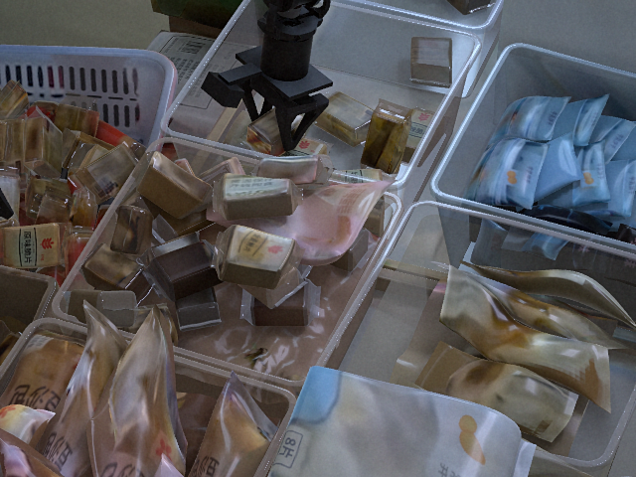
**Question:** Checking: how far is the clear bin at (457, 166) from my camera right now?
1. 5.07 m 2. 2.40 m
**Answer:** 2

**Question:** For this image, determine the depth of the blue sachet at (510, 175).
1. 0.56 m 2. 1.16 m 3. 2.42 m 4. 0.27 m
**Answer:** 3

**Question:** Checking: how far is the wrapped snack bag at (584, 360) from my camera right now?
1. 0.69 m 2. 1.49 m 3. 2.19 m 4. 1.02 m
**Answer:** 3

**Question:** How far apart, point to point, are the wrapped snack bag at (584, 360) and the clear bin at (457, 166)?
1. 0.20 m 2. 0.32 m
**Answer:** 2

**Question:** Between the spot at (162, 65) and the blue sachet at (510, 175), what's the distance?
1. 0.91 m 2. 0.54 m
**Answer:** 2

